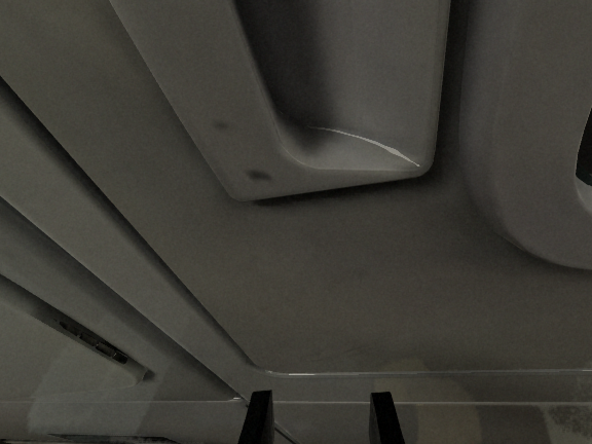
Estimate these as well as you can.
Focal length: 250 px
With the gripper as reference, the point at column 281, row 271 sits to the left.
The fingertips would draw even with the point at column 281, row 271 after a forward move of 3.4 cm.
Distance from the claw tips to the point at column 473, row 361 is estimated at 12.3 cm.
